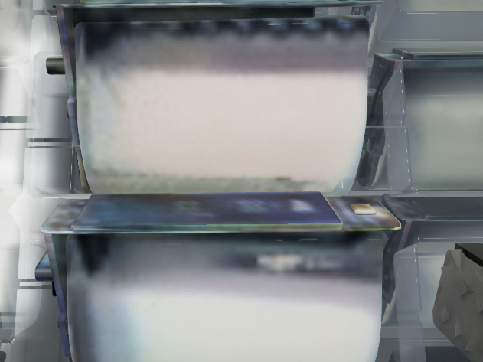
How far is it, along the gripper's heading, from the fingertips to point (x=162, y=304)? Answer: Approx. 1.0cm
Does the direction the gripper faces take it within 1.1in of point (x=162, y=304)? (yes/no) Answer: Yes
